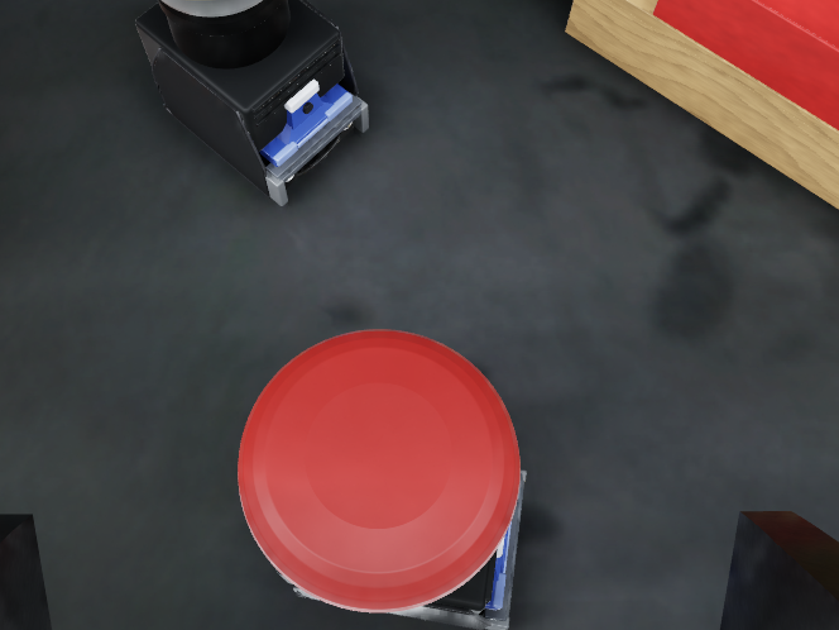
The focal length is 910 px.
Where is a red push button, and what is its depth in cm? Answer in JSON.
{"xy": [331, 437], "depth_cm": 12.4}
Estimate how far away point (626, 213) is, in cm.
21.7
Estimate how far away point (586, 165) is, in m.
0.222
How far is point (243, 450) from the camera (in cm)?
12.6
